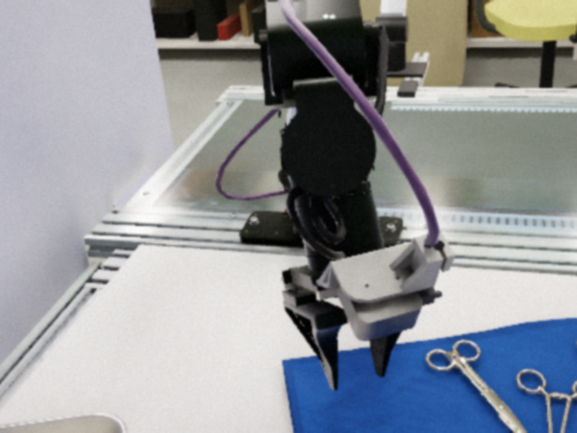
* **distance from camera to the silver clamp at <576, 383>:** 666 millimetres
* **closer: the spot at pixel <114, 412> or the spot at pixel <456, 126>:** the spot at pixel <114, 412>
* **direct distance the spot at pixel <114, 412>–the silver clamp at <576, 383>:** 420 millimetres
